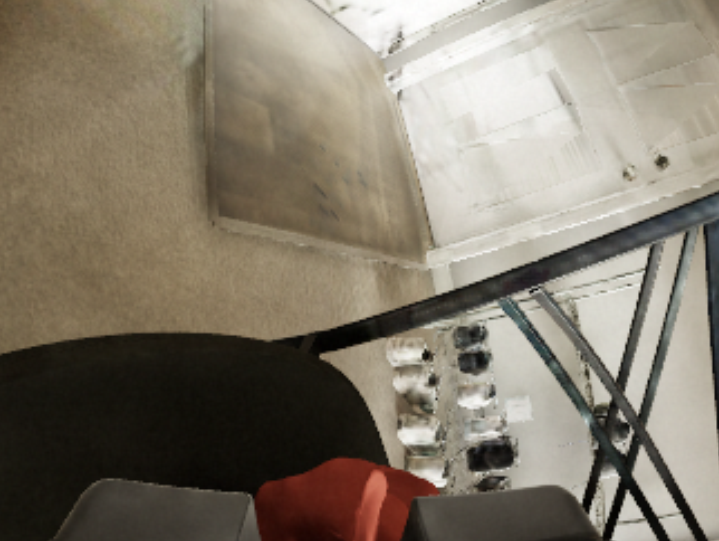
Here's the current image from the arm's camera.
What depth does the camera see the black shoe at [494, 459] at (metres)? Approx. 1.4 meters
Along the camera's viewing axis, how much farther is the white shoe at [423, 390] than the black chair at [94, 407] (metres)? Approx. 1.2 meters
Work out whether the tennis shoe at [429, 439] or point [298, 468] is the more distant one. The tennis shoe at [429, 439]
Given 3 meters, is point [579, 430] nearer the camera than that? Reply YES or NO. YES
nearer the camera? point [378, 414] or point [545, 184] Point [378, 414]
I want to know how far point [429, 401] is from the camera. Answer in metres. Approx. 1.5 meters
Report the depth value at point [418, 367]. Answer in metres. Approx. 1.5 meters
